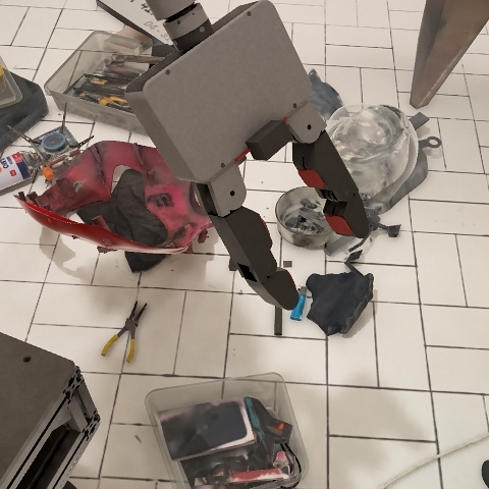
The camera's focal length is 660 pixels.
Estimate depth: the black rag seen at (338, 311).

134 cm

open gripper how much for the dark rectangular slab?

9 cm

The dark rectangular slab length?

15 cm

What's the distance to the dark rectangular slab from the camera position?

116 cm

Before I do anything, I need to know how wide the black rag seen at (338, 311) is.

12 cm

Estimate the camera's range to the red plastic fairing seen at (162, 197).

151 cm

